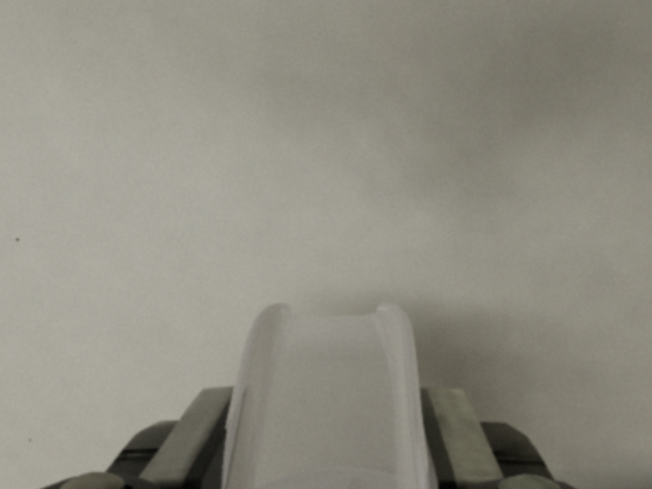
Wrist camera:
> Straight-line distance, pixel column 631, row 116 to pixel column 344, row 28, in centimeters? Tell me briefly.
7.6 cm
> Straight-line distance, pixel column 482, row 306 to pixel column 16, row 63, in centimeters? Tell me briefly.
13.4 cm
> Straight-line distance, pixel column 299, row 39 to pixel column 138, row 182, in centimeters? Tell me briefly.
5.5 cm
> Looking at this photo, what's the depth of pixel column 482, row 306, in centimeters? Tell me briefly.
Around 21.9 cm.
> Need depth of pixel column 631, row 116 from the camera. I need it in centimeters. Tell me briefly.
Depth: 20.6 cm.
> Could you estimate how far pixel column 16, row 63 is from the camera, in centimeters? Tell me briefly.
20.8 cm.
> Estimate the distance between the camera and pixel column 147, row 31. I need it in centimeters. Tell me briefly.
Somewhere near 20.5 cm.
